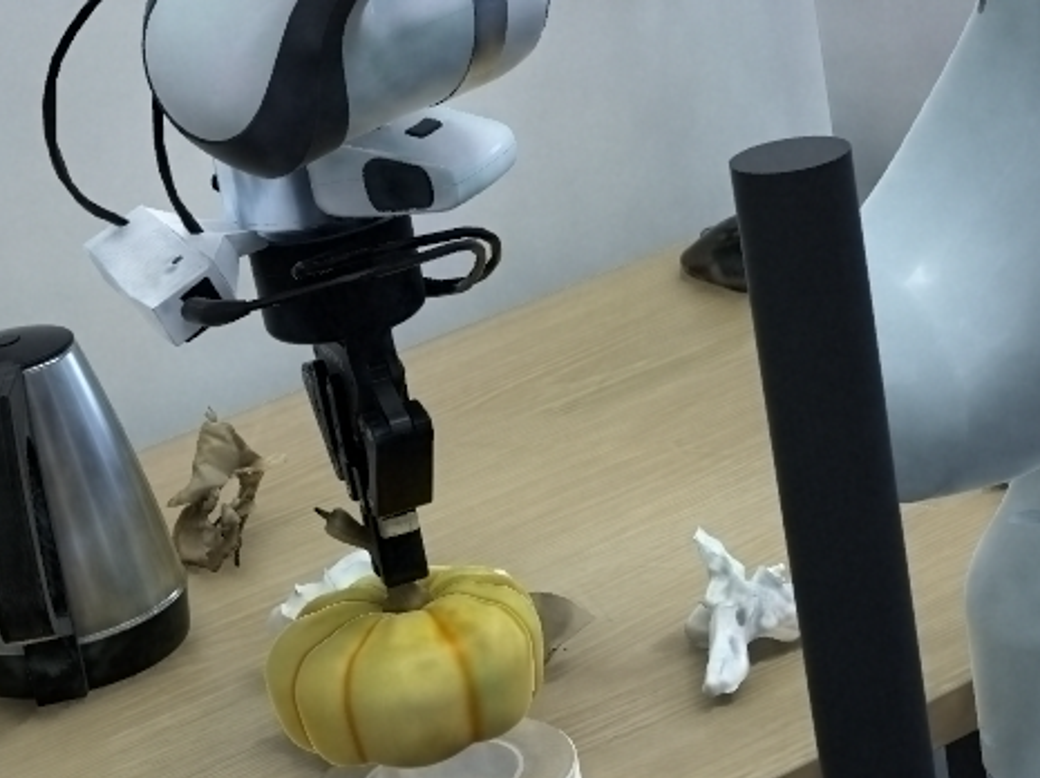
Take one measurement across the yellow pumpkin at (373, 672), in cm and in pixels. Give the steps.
Actual span ≈ 12.9 cm
Endpoints: (266, 686), (543, 652)
Span in pixels = √((543 − 266)² + (686 − 652)²) = 279 px
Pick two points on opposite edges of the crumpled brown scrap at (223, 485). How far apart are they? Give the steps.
Actual span ≈ 8.3 cm
Endpoints: (188, 565), (244, 440)
Span in pixels = √((244 − 188)² + (565 − 440)²) = 137 px
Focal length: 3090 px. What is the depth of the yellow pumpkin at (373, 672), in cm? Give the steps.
Distance from the camera = focal length × actual span / span in pixels = 3090 × 12.9 / 279 = 142.9 cm
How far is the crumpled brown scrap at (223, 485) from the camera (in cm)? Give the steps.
Distance from the camera = focal length × actual span / span in pixels = 3090 × 8.3 / 137 = 187.2 cm
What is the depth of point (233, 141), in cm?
120.7
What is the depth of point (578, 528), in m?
1.820
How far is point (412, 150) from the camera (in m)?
1.318
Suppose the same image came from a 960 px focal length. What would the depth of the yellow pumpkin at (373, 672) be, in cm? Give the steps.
Distance from the camera = focal length × actual span / span in pixels = 960 × 12.9 / 279 = 44.4 cm
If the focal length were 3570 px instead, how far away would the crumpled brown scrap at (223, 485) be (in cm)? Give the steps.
Distance from the camera = focal length × actual span / span in pixels = 3570 × 8.3 / 137 = 216.3 cm
